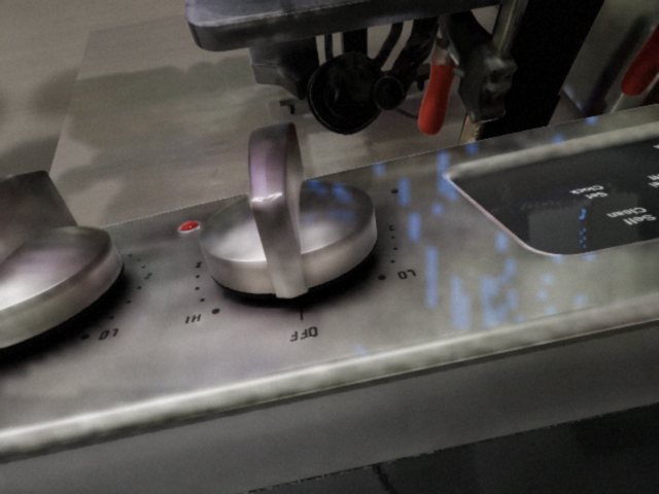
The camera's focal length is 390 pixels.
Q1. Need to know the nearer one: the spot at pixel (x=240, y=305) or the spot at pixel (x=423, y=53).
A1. The spot at pixel (x=240, y=305).

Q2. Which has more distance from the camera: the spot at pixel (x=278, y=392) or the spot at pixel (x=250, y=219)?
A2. The spot at pixel (x=250, y=219).

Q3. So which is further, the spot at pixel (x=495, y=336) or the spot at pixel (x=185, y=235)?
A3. The spot at pixel (x=185, y=235).

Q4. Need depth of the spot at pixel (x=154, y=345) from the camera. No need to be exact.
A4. About 0.10 metres.

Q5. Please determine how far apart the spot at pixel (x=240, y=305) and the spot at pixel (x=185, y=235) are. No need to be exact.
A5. About 0.06 metres.

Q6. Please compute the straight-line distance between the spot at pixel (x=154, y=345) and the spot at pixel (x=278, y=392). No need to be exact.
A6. About 0.04 metres.

